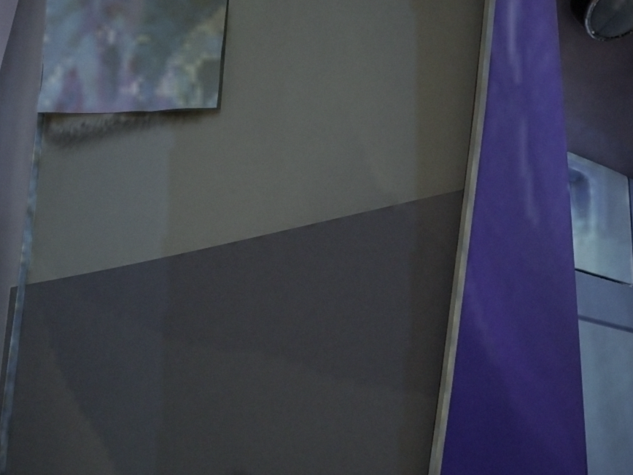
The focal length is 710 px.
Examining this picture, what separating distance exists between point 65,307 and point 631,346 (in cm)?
56.5

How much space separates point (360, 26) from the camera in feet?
0.316

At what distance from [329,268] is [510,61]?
0.136ft

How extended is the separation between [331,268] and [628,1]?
0.454 m

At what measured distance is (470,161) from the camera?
0.163 feet

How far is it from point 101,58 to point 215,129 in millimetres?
36

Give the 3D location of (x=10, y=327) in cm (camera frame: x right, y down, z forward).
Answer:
(-5.7, 1.7, 13.2)

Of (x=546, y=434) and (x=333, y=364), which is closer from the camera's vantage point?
(x=546, y=434)

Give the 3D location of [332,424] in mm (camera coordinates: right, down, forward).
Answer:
(2, 22, 86)

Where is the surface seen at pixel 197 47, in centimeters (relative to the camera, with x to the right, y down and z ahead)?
(-1.9, -3.1, 11.6)

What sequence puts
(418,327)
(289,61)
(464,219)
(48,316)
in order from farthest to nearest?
1. (48,316)
2. (289,61)
3. (418,327)
4. (464,219)

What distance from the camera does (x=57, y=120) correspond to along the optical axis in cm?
13.8

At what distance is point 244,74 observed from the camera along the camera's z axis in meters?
0.109

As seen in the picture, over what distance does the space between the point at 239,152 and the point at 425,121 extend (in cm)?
3.1

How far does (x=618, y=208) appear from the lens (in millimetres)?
619

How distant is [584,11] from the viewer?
47.0 cm

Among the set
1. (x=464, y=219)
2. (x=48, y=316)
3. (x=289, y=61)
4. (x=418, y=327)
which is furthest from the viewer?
(x=48, y=316)

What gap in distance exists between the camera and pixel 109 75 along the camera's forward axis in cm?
12.9

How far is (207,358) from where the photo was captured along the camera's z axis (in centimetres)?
10.0

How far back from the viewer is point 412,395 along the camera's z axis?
0.080 meters

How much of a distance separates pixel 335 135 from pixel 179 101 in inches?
1.29

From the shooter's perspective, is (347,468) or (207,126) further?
(207,126)
